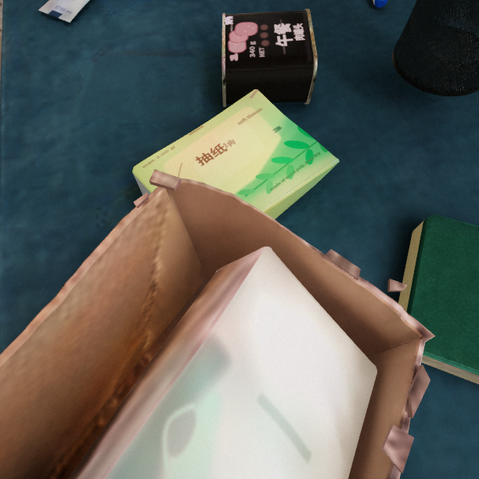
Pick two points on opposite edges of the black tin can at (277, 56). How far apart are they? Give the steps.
Physical span ≈ 8.7 cm
Edges: (221, 59), (316, 55)
Span in pixels = sqrt((316 - 221)^2 + (59 - 55)^2) = 95 px
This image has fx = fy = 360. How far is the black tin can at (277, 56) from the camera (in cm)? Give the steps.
Depth = focal length * physical span / span in pixels = 360 * 8.7 / 95 = 33.0 cm
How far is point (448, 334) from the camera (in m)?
0.24
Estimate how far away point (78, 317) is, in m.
0.17
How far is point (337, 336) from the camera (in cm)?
15.7
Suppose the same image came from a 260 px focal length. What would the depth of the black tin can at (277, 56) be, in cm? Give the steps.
Depth = focal length * physical span / span in pixels = 260 * 8.7 / 95 = 23.8 cm
